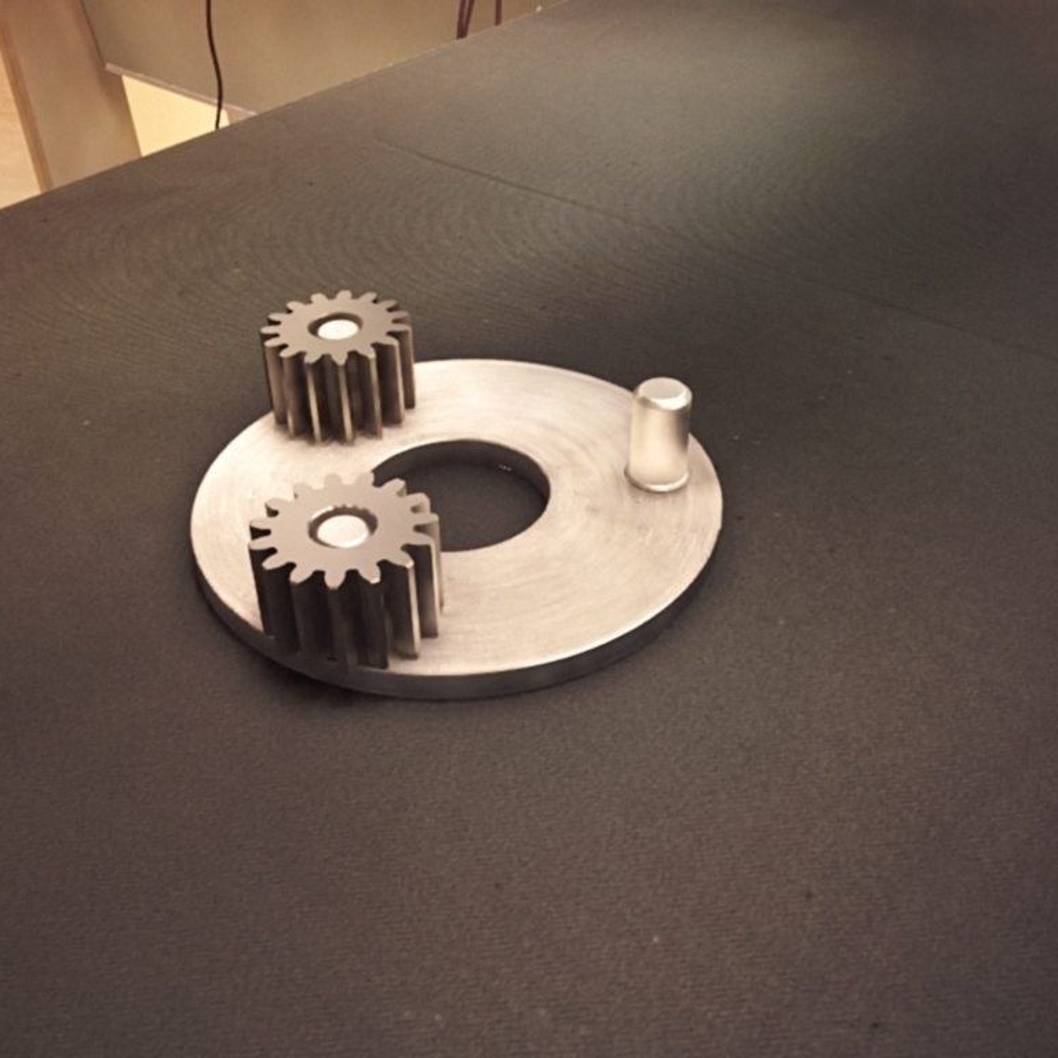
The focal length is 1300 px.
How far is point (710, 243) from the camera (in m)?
0.463
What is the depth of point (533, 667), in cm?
28.6
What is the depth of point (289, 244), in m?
0.487
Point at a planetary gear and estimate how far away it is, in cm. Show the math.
Location: (372, 609)
Edge pixels: (254, 588), (440, 556)
Size in pixels = sqrt((440 - 254)^2 + (588 - 556)^2) = 189 px
Real size ≈ 4.2 cm
Distance = focal length * real size / size in pixels = 1300 * 4.2 / 189 = 28.9 cm
